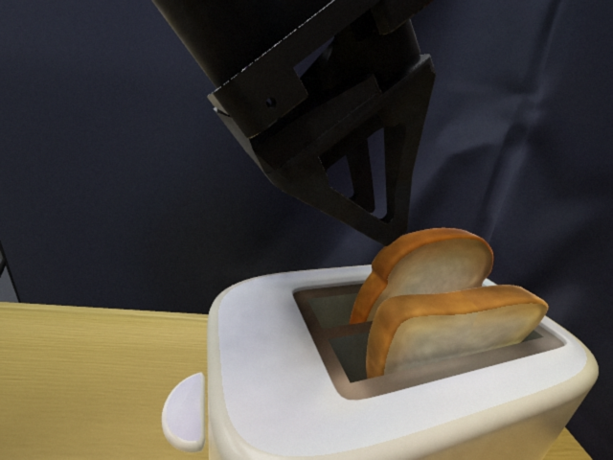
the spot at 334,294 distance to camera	190mm
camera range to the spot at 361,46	88mm
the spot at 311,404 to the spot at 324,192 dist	86mm
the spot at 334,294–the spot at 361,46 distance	143mm
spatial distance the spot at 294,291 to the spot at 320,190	101mm
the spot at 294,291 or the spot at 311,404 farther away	the spot at 294,291
